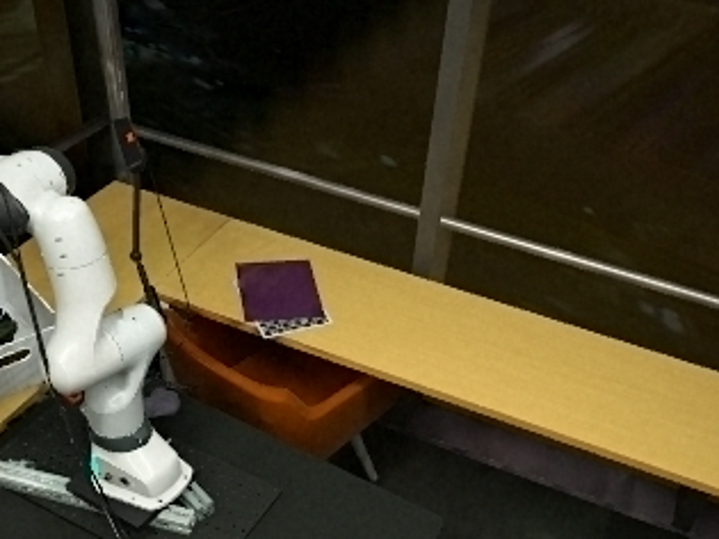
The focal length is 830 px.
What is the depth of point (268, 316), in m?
2.380
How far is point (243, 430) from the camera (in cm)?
203.2
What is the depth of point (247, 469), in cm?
194.3
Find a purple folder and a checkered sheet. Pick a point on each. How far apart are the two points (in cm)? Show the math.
Purple folder: at (291, 284), depth ≈ 250.6 cm
Checkered sheet: at (277, 330), depth ≈ 234.4 cm
Gap in the image plane ≈ 14.6 cm
Depth gap = 250.6 − 234.4 = 16.2 cm
Total distance = √(gap in the image plane² + depth gap²) = √(14.6² + 16.2²) = 21.8 cm
